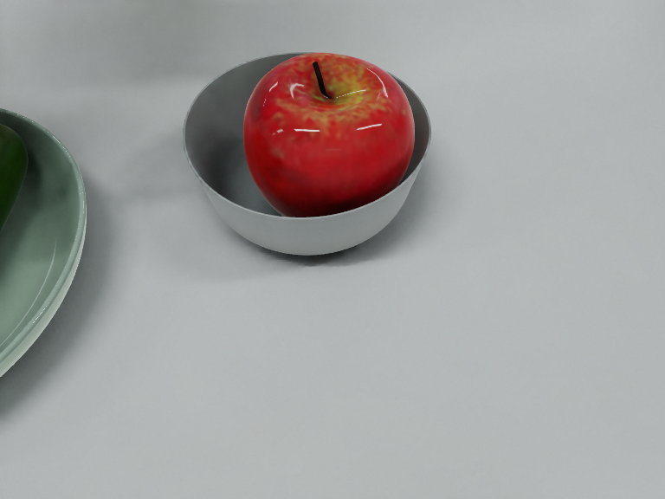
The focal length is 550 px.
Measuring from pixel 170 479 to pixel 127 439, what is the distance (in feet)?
0.082

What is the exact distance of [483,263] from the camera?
27.4 centimetres

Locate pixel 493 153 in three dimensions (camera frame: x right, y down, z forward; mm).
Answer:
(94, -56, 321)

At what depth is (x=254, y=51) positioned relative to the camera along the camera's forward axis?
380mm

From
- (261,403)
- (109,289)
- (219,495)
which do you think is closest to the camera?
(219,495)

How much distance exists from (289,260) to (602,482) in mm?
164

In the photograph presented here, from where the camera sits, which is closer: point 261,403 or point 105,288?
point 261,403

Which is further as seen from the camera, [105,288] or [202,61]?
[202,61]

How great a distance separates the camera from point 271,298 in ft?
0.859

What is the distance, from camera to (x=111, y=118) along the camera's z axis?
33.8 centimetres

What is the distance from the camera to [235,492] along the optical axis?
21.0cm

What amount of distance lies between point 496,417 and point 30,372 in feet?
0.656

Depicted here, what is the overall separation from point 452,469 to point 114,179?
9.01 inches

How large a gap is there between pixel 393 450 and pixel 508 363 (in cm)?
6.5

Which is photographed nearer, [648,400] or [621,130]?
[648,400]

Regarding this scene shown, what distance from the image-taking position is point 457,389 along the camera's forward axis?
0.235 metres

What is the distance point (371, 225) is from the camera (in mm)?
255

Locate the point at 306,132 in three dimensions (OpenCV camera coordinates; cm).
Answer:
(-1.0, -4.8, 22.5)

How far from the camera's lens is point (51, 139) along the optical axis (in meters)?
0.282

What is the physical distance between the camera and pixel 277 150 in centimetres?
23.1

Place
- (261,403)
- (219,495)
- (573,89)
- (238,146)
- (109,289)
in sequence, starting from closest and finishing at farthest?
(219,495), (261,403), (109,289), (238,146), (573,89)

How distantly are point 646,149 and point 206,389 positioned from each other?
0.919ft

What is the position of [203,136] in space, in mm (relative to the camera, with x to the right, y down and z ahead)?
(-67, -58, 284)
